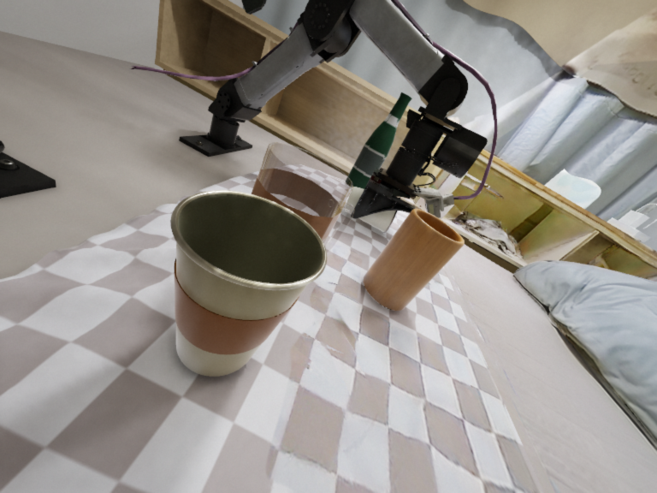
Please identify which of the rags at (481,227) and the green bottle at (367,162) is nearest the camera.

Of the rags at (481,227) and the green bottle at (367,162), nearest the camera position is the green bottle.

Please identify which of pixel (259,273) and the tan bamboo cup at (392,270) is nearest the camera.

Of pixel (259,273) and the tan bamboo cup at (392,270), nearest the camera position is pixel (259,273).

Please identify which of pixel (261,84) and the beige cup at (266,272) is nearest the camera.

Of pixel (261,84) and the beige cup at (266,272), nearest the camera position is the beige cup at (266,272).

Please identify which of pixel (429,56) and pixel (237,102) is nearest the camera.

Of pixel (429,56) and pixel (237,102), nearest the camera position is pixel (429,56).

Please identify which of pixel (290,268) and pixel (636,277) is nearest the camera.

Of pixel (290,268) and pixel (636,277), nearest the camera position is pixel (290,268).

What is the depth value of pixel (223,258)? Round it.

Pixel (223,258) lies at roughly 18 cm from the camera.

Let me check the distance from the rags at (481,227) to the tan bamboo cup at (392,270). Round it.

Taking depth into account, the rags at (481,227) and the tan bamboo cup at (392,270) are 96 cm apart.

